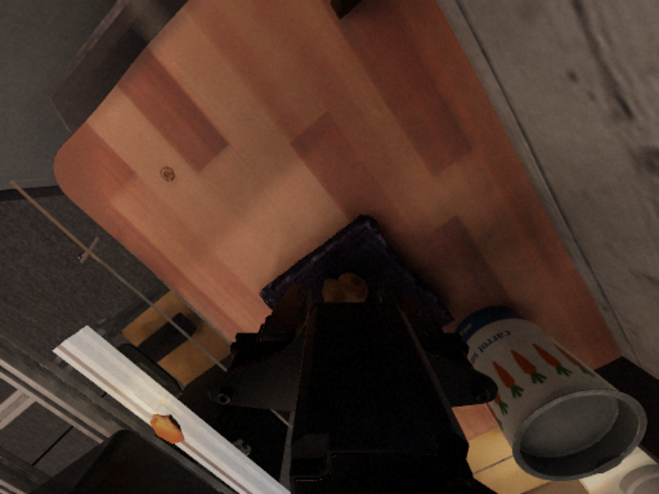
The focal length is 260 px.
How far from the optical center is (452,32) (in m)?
0.14

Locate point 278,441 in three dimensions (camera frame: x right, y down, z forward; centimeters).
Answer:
(-9.7, 37.4, 49.7)

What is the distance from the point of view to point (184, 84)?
0.15 metres

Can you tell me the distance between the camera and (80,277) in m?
0.77

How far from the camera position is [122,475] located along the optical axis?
21.7cm

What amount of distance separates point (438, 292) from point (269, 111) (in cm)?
16.9

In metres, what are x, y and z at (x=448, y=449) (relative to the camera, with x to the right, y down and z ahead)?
(0.020, 0.034, 0.043)

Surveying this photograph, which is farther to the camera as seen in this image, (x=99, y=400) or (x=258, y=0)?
(x=99, y=400)

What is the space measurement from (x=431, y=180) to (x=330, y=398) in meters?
0.15

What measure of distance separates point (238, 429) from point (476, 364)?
44.1 centimetres

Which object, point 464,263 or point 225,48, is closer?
point 225,48

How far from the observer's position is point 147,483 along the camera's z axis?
8.92 inches

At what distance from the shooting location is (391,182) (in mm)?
168

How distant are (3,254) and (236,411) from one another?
86.8 cm

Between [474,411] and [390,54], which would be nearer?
[390,54]

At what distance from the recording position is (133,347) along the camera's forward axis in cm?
23.4

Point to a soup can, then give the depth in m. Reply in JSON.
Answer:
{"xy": [536, 380], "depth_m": 0.137}

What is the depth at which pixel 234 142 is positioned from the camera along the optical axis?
0.528 ft
